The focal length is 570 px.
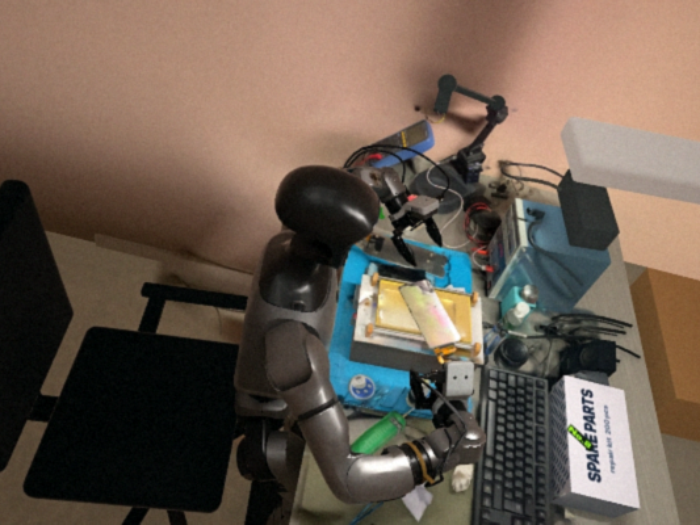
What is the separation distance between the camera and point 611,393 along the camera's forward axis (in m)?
1.14

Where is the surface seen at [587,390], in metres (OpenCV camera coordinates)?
(0.482, 0.260, 1.137)

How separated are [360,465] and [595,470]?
50.8 centimetres

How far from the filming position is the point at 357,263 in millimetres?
1345

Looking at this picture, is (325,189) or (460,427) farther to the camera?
(460,427)

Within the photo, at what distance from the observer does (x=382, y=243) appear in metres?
1.39

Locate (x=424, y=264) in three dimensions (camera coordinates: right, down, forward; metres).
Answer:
(0.180, 0.005, 1.370)

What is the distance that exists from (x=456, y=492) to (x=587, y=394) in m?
0.34

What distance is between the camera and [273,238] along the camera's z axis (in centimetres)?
92.1

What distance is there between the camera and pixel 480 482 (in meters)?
1.05

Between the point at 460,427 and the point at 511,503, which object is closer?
the point at 460,427

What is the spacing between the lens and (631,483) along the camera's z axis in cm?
102.6

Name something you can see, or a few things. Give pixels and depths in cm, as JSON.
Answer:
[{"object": "black jointed stand", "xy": [473, 164], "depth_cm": 148.8}, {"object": "blue power supply", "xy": [556, 293], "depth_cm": 131.0}]

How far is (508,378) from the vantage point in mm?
1193

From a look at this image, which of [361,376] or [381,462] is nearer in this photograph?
[381,462]

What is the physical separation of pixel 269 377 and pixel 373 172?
19.77 inches

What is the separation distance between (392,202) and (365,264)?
0.735ft

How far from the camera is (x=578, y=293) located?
1.30 meters
